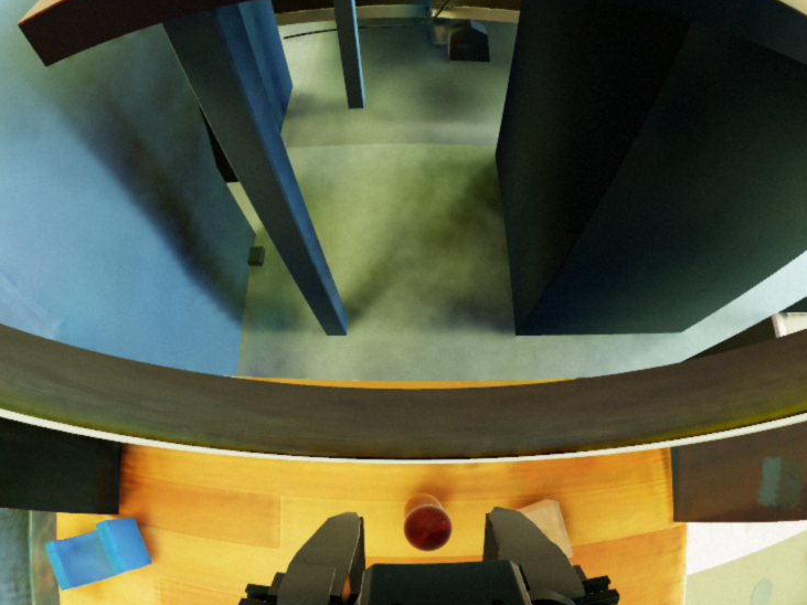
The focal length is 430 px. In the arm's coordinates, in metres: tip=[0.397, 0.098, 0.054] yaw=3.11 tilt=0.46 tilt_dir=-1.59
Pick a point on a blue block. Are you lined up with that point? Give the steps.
Blue block: pixel (110, 550)
Going straight down, the gripper lands at: (419, 509)
Offset right in the image: about -0.162 m
Offset up in the image: about -0.037 m
Image right, in the arm's axes = (cos(yaw), sin(yaw)) = (cos(3.11), sin(3.11)) = (-1.000, 0.032)
Image up, in the arm's axes = (-sin(yaw), cos(yaw)) = (-0.032, -1.000)
Move = offset right * image right + offset up * image up = -0.162 * (-1.000, 0.032) + (-0.037) * (-0.032, -1.000) = (0.163, 0.032) m
New position = tip + move = (0.397, 0.098) + (0.163, 0.032) = (0.560, 0.130) m
Length of the move = sqrt(0.163^2 + 0.032^2) = 0.166 m
Lined up (within 0.02 m)? 0.166 >= 0.02, so no
